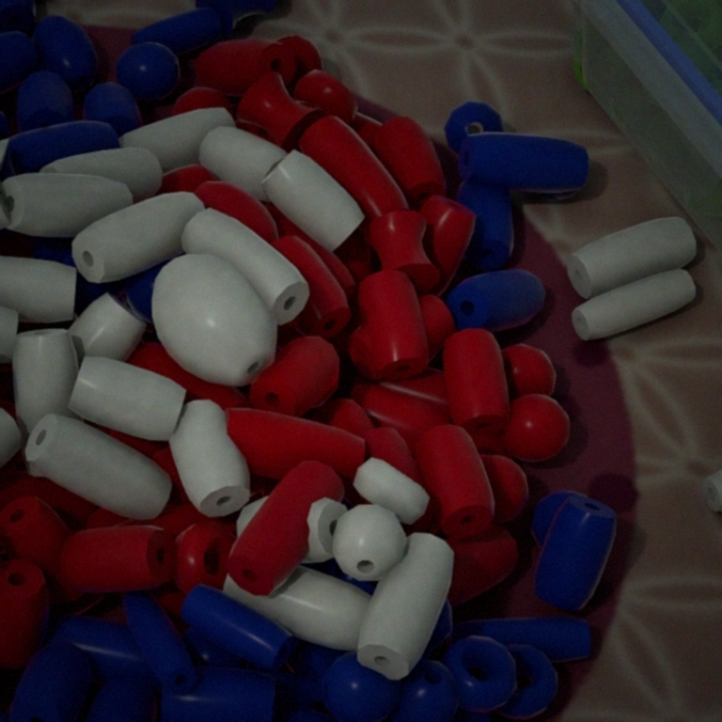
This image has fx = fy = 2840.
What's the distance from my viewpoint to the red cylinder located at (463, 484) (cm)? Estimated at 63.2 cm.
For my depth test, please say which of the point at (557, 211) and the point at (91, 365) is the farther object. The point at (557, 211) is further away.
Range to the point at (278, 547) (cm)? Roughly 60.2 cm from the viewpoint.
Quick check: how far is the point at (91, 365) from the point at (278, 547) (cm)? Around 6.1 cm, point to point.
Find out if the point at (429, 119) is farther than 100 cm from the camera no
Please tell me the depth of the point at (623, 606) as seen from the camera. Report lengths in cm. 66.1 cm.
In three-dimensional space, how far apart are the red cylinder located at (463, 484) and the point at (557, 211) (cm)? ~13.2 cm
